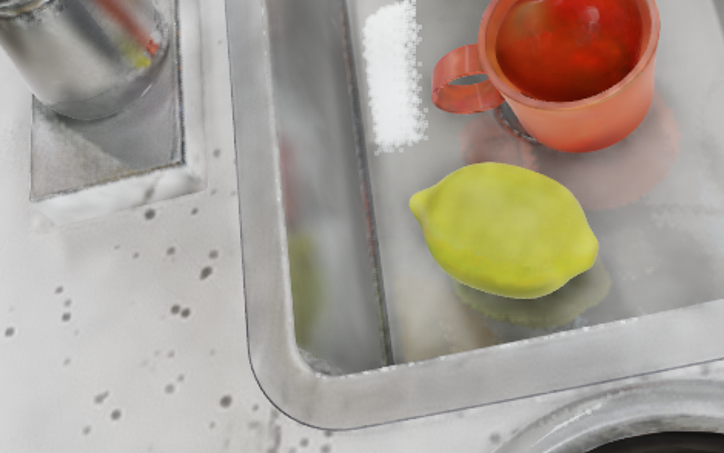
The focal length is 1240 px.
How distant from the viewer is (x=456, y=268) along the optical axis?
386 mm

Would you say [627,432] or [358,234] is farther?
[358,234]

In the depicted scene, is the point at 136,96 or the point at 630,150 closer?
the point at 136,96

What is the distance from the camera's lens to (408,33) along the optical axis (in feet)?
1.501

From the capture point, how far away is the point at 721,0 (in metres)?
0.426

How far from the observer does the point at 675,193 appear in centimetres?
40.3

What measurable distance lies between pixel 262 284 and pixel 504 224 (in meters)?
0.076

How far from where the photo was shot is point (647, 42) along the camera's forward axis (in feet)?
1.294

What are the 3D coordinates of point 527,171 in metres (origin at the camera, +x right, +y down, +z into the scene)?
(0.051, -0.017, 0.388)

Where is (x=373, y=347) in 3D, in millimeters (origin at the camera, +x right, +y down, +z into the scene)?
(4, 39, 401)

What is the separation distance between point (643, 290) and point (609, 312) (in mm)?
12

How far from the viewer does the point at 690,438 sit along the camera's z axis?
286mm

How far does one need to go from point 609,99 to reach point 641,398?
0.113 meters

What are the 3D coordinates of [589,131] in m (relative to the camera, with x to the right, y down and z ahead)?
(0.073, -0.030, 0.400)

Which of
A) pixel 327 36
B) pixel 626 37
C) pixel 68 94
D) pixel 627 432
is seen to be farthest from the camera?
pixel 327 36

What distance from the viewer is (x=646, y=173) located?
408mm

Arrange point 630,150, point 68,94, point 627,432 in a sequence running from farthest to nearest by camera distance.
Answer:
point 630,150, point 68,94, point 627,432

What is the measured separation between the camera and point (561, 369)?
0.319 metres

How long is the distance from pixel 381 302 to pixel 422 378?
89mm

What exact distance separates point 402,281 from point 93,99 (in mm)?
121

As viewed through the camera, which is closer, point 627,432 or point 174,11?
point 627,432

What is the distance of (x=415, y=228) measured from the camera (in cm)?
42.4

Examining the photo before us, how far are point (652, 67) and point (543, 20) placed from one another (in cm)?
3.8
